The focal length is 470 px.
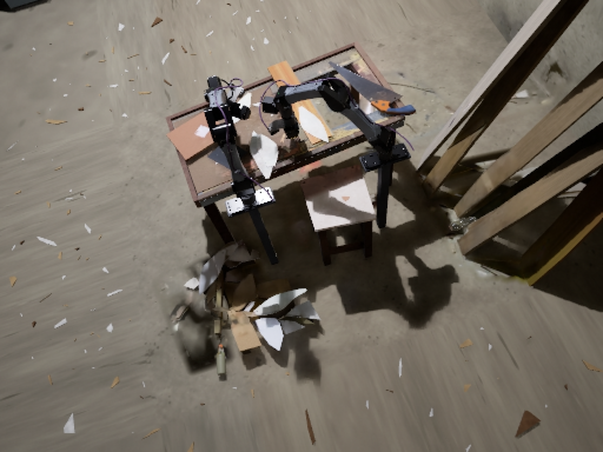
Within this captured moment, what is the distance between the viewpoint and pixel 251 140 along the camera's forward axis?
7.172ft

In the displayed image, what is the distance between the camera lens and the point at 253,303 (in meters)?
2.37

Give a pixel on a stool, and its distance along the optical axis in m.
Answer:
(329, 194), 2.198 m

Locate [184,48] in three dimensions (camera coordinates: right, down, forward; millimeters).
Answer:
(-871, -1317, 3476)

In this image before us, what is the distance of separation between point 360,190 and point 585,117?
4.637 ft

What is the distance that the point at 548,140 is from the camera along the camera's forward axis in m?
1.90

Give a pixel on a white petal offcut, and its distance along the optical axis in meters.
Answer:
[267, 330], 2.276 meters

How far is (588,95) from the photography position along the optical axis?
170.3cm

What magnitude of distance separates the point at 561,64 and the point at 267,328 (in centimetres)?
220.0

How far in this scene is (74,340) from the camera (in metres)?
2.47

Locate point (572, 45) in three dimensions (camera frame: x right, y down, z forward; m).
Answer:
(1.461, -0.973, 2.517)

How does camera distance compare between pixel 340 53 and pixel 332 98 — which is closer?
pixel 332 98

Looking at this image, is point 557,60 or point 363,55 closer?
point 363,55

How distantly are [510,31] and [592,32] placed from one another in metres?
0.77

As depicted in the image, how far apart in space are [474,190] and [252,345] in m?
1.35

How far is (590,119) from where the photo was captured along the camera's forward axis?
8.351 feet

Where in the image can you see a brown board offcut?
(245, 328)

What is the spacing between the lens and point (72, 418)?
228.2 centimetres

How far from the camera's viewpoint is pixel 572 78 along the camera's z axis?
259.1 centimetres

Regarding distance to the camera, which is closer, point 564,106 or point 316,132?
point 564,106

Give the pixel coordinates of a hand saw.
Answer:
[378, 92]
